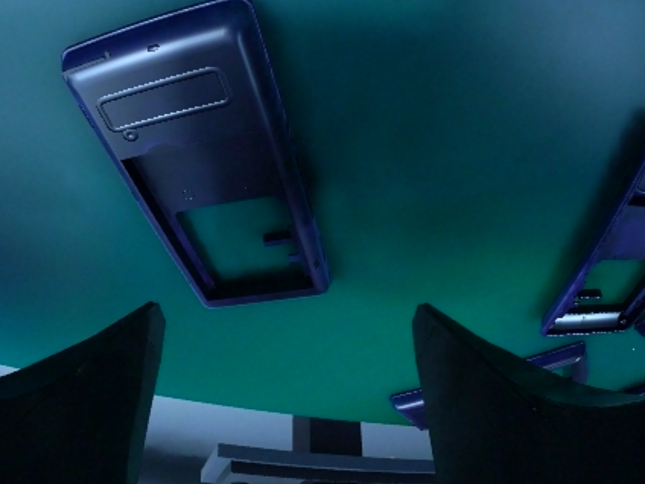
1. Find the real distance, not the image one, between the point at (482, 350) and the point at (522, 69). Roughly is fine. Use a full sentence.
The estimated distance from the point at (522, 69) to the point at (482, 350) is 8 centimetres.
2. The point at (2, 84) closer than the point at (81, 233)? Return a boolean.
True
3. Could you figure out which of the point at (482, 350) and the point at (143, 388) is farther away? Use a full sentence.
Of the point at (482, 350) and the point at (143, 388), the camera is farther from the point at (143, 388).
